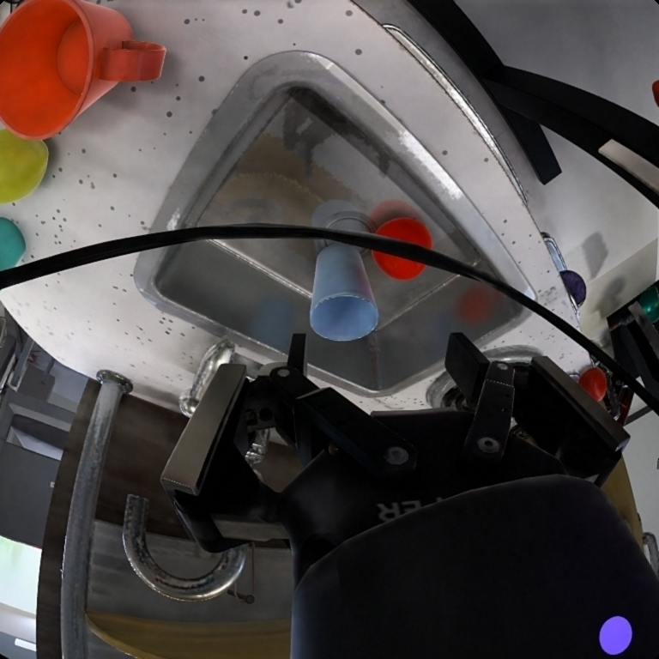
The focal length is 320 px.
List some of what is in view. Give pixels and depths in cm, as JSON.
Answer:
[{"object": "blue cup", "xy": [332, 306], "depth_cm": 25.5}]

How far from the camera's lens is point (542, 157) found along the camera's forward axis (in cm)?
57.7

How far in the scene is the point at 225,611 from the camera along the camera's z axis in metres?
0.222

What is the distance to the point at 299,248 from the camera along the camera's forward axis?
25.1cm

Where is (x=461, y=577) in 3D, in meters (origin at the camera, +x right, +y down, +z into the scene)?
(0.016, 0.030, 0.028)

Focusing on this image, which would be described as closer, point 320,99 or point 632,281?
point 320,99

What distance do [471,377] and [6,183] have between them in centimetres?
23.8

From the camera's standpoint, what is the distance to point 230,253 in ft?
0.818

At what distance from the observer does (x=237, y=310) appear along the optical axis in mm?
233

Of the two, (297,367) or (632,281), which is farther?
(632,281)

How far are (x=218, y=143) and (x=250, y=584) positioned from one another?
0.384 m

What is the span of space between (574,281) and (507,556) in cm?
34.5

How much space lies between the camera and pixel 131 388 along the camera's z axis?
28.9 centimetres

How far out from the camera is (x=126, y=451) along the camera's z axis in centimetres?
27.3

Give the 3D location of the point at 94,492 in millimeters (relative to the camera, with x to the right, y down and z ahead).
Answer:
(-211, 147, 205)

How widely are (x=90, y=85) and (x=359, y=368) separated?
0.288 metres

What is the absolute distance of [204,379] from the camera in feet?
0.683

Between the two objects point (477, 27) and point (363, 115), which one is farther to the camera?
point (477, 27)
